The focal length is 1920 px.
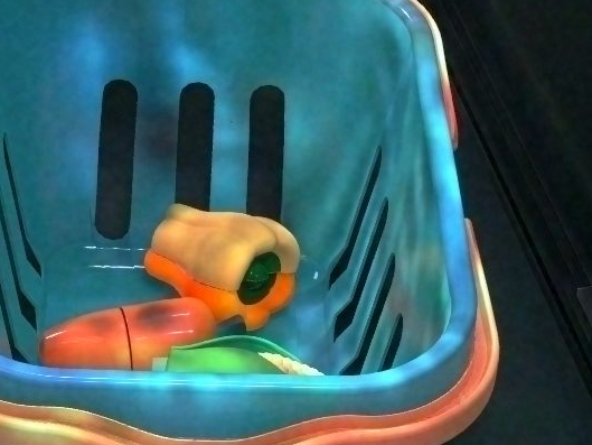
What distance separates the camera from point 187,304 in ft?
2.442

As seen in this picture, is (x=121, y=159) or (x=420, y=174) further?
(x=121, y=159)

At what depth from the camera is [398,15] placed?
0.744 metres

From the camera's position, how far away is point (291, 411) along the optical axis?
58.4 cm

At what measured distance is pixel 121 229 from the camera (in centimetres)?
83.4

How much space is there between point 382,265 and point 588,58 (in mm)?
156

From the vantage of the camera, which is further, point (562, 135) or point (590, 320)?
point (562, 135)

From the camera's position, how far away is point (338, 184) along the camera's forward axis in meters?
0.798

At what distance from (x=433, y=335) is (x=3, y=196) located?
0.626 feet

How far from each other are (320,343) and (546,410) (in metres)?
0.095

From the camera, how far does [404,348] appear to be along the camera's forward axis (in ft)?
2.205

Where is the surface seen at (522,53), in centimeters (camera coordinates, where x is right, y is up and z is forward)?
(10.7, 8.0, 90.8)

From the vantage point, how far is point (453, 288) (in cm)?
62.2

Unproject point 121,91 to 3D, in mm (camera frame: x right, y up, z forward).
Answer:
(-83, 62, 911)

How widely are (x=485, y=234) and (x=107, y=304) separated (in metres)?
0.174

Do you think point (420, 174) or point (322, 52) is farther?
point (322, 52)

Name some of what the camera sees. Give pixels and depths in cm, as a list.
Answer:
- orange pepper (206, 252): 75.9 cm
- teal basket (19, 67): 75.7 cm

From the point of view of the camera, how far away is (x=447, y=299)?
626 millimetres
